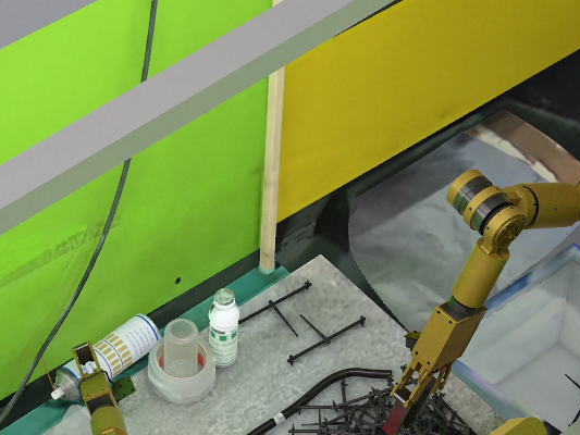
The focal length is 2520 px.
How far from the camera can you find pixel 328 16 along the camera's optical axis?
285.5cm

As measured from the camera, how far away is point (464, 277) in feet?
11.61

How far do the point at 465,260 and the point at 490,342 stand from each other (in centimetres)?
22.5

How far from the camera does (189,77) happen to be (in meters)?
2.78

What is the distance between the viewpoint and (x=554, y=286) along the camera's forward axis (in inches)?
190.88

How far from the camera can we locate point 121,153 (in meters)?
2.74

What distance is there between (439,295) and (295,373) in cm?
69.0

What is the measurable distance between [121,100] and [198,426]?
1276mm

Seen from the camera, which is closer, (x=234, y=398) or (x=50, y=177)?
(x=50, y=177)

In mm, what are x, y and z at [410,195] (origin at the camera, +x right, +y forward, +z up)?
(217, 4524, 40)

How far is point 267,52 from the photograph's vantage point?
2.81m

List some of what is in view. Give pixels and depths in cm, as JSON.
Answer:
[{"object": "white bottle", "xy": [223, 350], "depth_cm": 398.6}, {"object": "scrap runner", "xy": [378, 392], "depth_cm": 395.2}, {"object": "black plastic sprue", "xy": [328, 339], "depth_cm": 404.9}, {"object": "clear tape roll", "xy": [160, 386], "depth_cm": 395.7}, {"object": "black bent tube", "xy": [328, 381], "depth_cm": 399.6}, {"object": "dark cable", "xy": [2, 417], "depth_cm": 385.7}]

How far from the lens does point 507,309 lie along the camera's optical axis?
4773 millimetres

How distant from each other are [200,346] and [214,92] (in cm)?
124.5

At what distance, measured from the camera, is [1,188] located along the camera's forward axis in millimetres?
2664

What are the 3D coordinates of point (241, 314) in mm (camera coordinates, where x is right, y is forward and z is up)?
(-79, 4094, -158)

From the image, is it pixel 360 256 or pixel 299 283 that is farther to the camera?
pixel 360 256

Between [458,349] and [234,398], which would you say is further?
[234,398]
